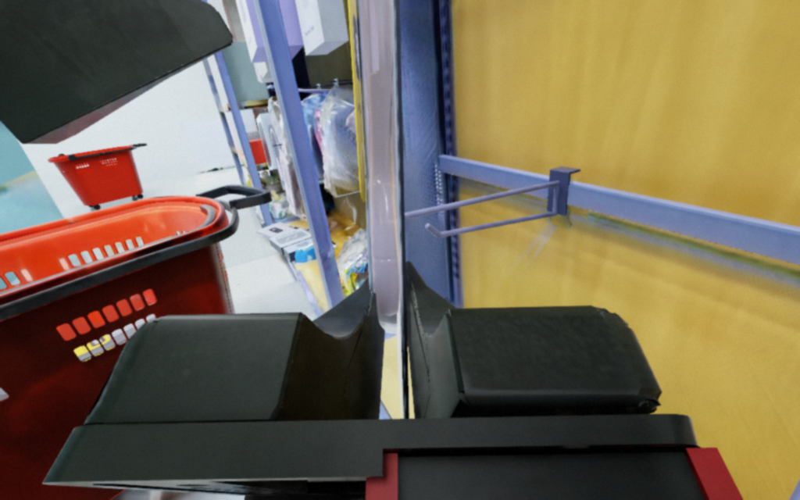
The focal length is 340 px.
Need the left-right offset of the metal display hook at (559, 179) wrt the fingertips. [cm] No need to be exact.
right: 20 centimetres
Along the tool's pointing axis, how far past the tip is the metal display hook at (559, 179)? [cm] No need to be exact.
23 centimetres
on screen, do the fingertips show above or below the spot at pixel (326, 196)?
below
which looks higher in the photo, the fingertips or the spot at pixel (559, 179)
the spot at pixel (559, 179)
